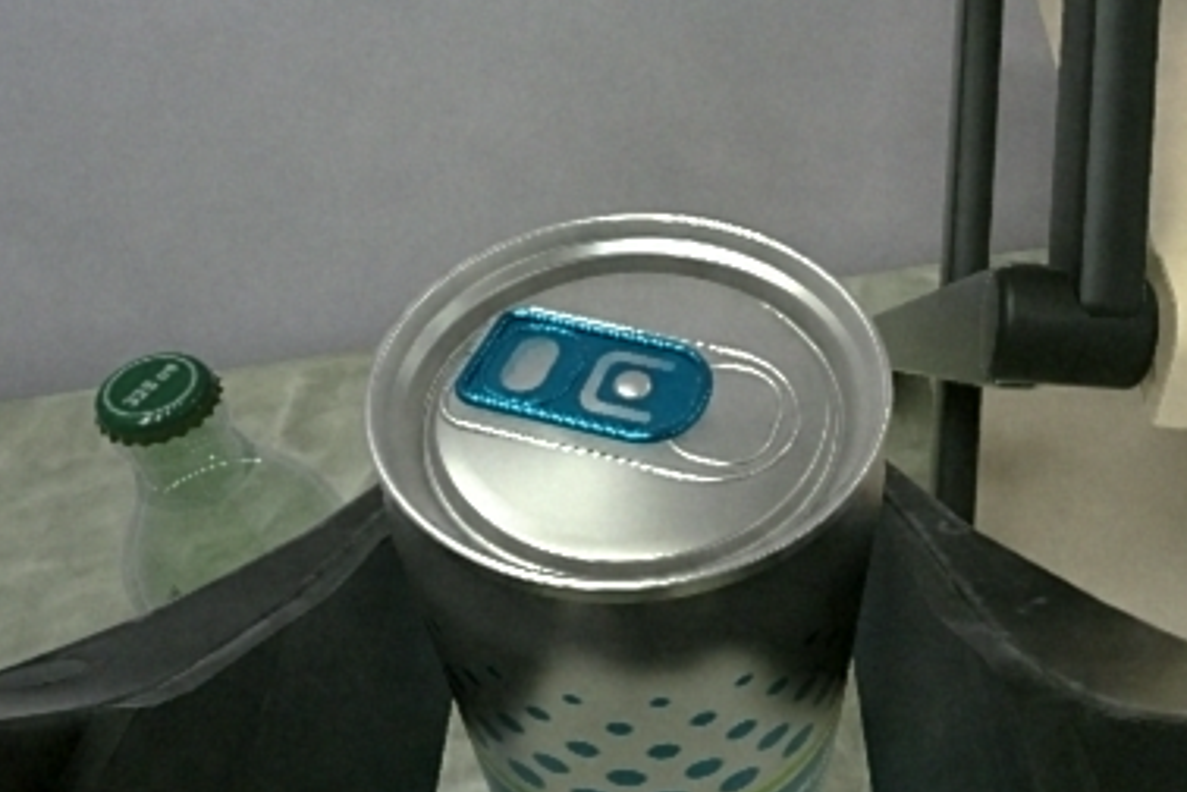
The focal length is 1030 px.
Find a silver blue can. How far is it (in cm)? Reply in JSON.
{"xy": [654, 601], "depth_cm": 8.9}
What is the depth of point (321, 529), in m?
0.107
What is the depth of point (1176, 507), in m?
0.411
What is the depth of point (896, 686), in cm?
10.5
